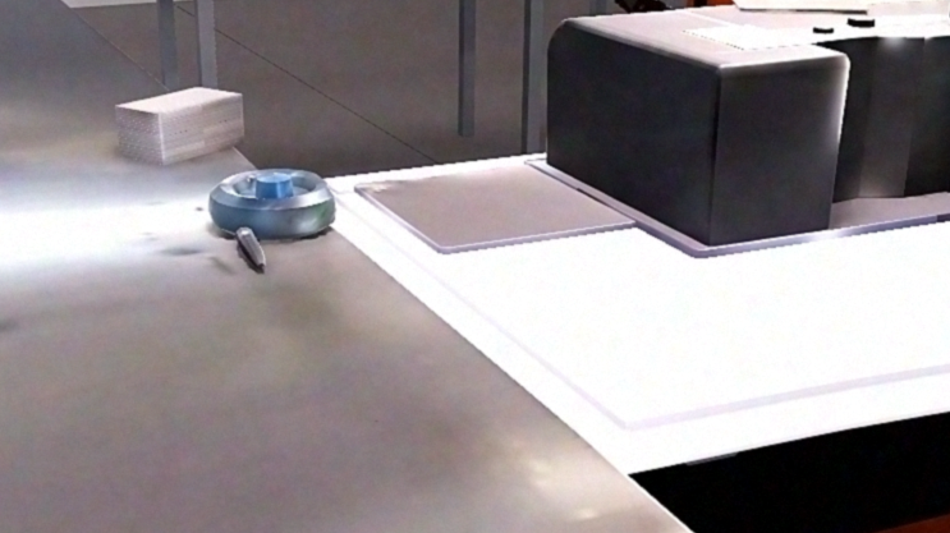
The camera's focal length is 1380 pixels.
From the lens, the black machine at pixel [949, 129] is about 113.3cm away.
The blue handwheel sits 116.7cm from the camera.
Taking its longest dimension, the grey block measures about 13.5cm.
